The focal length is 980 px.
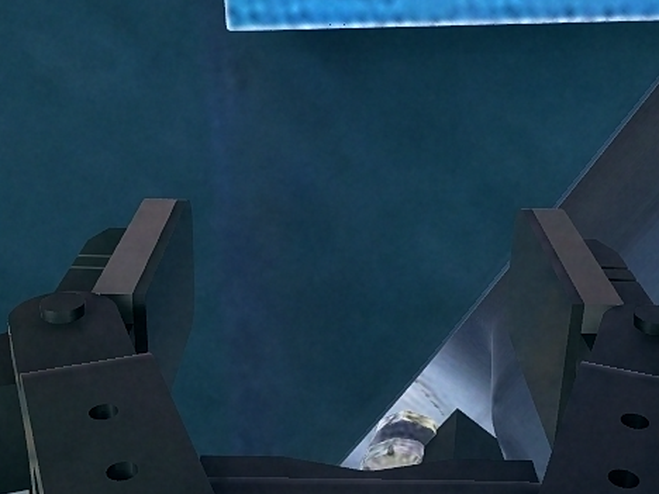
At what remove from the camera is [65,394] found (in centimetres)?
8.7

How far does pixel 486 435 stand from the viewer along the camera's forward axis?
0.630 metres

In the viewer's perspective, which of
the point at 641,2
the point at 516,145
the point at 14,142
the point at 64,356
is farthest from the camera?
the point at 14,142

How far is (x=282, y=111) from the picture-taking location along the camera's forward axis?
23.5cm

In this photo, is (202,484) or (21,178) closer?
(202,484)

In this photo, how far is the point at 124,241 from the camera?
135 millimetres

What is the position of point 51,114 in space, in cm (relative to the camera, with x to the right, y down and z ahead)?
(-6.9, -3.3, 24.5)

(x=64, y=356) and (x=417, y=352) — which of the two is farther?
(x=417, y=352)

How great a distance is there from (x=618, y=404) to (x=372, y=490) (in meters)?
0.024

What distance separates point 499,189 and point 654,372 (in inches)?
5.21

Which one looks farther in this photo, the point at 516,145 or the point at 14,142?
the point at 14,142

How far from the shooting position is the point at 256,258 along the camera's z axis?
24.8 centimetres

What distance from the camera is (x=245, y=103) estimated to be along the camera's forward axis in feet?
0.773

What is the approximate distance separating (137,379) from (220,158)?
15.5cm

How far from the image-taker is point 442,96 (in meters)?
0.227

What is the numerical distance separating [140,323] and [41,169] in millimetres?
141

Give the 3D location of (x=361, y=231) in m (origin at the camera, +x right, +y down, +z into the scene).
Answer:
(0.008, -0.004, 0.241)

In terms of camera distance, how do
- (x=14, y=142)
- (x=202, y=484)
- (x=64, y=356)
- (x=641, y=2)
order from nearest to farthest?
(x=202, y=484)
(x=64, y=356)
(x=641, y=2)
(x=14, y=142)

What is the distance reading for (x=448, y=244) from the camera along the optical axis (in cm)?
23.9

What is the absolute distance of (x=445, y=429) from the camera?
62.4 cm

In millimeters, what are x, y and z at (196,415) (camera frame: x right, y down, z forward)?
(-36, 46, 266)

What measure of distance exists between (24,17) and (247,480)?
0.182m
